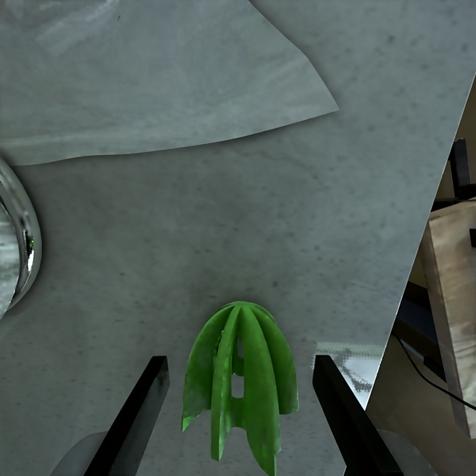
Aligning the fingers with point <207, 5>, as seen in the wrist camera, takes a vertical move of 18.4 centimeters up.
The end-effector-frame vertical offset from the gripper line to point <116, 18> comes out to 18.3 centimeters up.
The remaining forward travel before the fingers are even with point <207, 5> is 1.8 centimeters.
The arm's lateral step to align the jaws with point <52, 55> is 9.7 centimeters to the left.
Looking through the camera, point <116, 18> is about 7.5 centimeters away.
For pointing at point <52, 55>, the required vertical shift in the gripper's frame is up.
